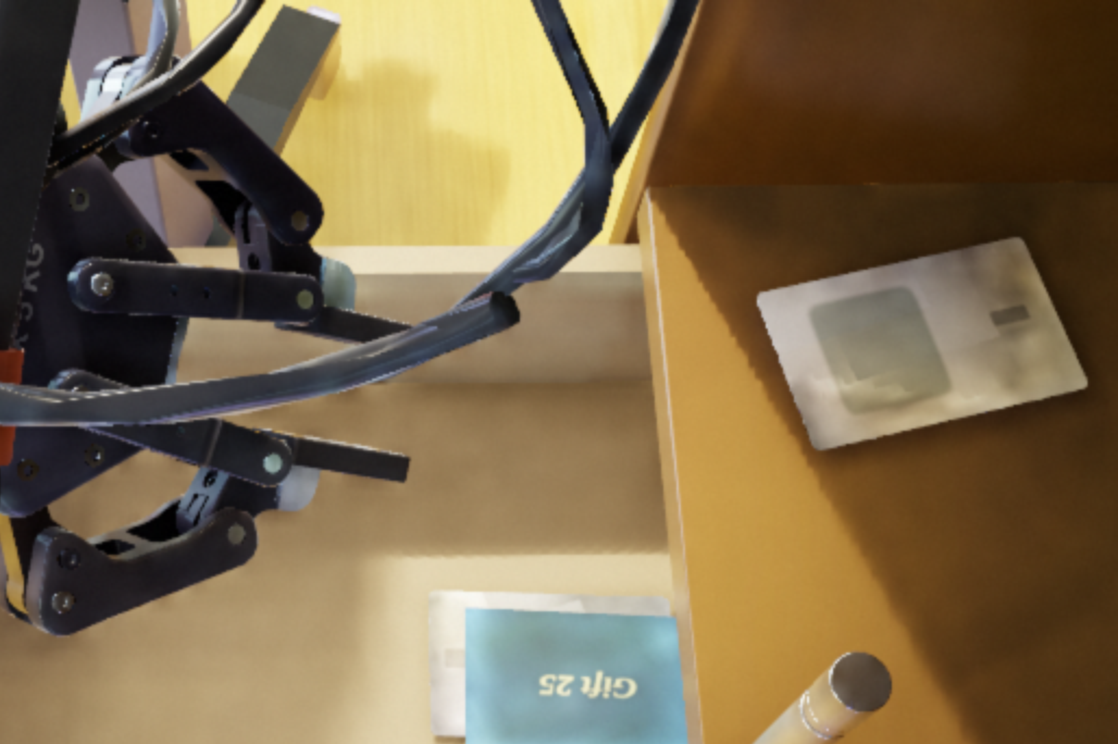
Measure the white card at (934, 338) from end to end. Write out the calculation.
True span ≈ 8.7 cm
Edge pixels: (785, 373), (1054, 310)
Span in the image = sqrt((1054 - 785)^2 + (373 - 310)^2) = 276 px
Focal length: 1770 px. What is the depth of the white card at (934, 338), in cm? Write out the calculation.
Distance = focal length * true span / span in the image = 1770 * 8.7 / 276 = 55.8 cm
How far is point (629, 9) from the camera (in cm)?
191.6
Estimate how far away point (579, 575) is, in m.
0.636
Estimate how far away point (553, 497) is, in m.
0.647
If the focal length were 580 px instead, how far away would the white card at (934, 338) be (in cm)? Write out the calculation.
Distance = focal length * true span / span in the image = 580 * 8.7 / 276 = 18.3 cm
